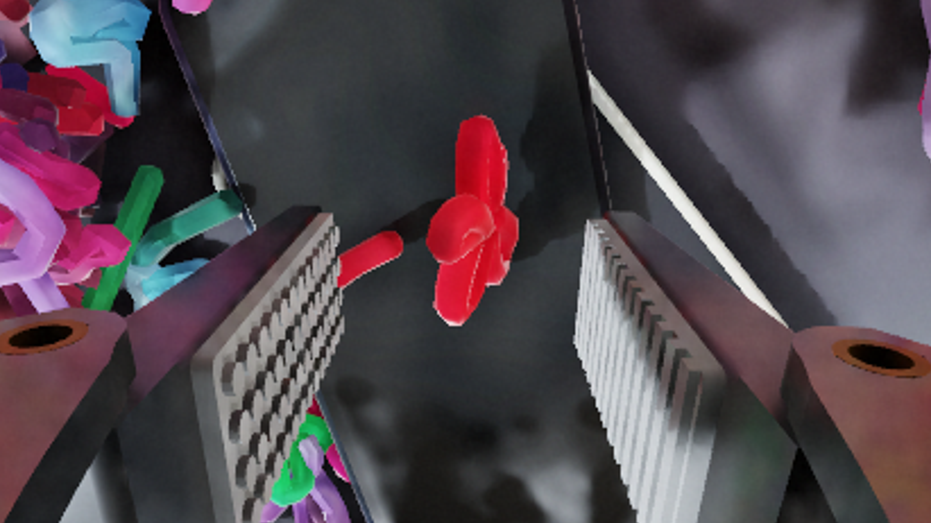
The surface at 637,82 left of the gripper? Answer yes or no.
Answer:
No
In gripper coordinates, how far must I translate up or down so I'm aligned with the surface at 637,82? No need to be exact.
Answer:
Up 1 inch
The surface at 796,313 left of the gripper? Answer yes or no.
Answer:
No
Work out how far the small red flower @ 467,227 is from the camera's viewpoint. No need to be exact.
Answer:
4 inches
